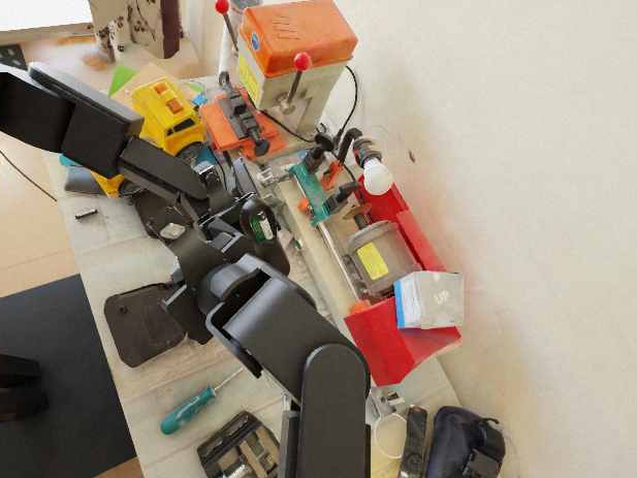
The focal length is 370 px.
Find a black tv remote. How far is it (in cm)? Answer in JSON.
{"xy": [416, 451], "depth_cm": 70.6}
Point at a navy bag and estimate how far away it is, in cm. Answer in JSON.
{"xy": [457, 449], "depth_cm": 69.4}
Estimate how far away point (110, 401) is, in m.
1.121
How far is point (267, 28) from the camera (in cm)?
62.2
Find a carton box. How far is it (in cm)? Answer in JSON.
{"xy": [433, 297], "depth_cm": 59.8}
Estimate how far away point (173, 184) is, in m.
0.581
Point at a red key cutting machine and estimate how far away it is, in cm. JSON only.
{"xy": [339, 243], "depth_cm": 80.7}
